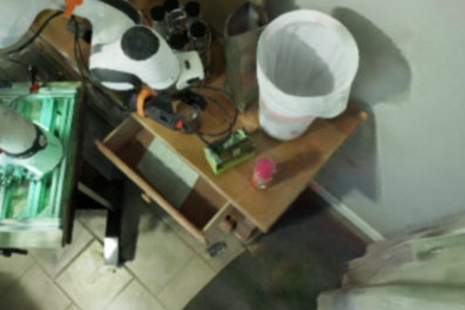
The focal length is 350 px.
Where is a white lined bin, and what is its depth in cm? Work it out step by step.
Pixel: (302, 42)
Opposite edges: (307, 9), (307, 127)
Size in the image = 127 - 9 = 118 px
Physical size ≈ 30.7 cm
Depth = focal length · physical size / size in the image = 350 · 30.7 / 118 = 91.1 cm
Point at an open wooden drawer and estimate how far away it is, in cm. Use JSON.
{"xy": [202, 223], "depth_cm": 128.4}
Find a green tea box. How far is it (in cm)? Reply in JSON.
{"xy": [224, 155], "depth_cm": 95.3}
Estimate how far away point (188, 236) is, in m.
1.92
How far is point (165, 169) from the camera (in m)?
1.35
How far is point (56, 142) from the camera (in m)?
1.15
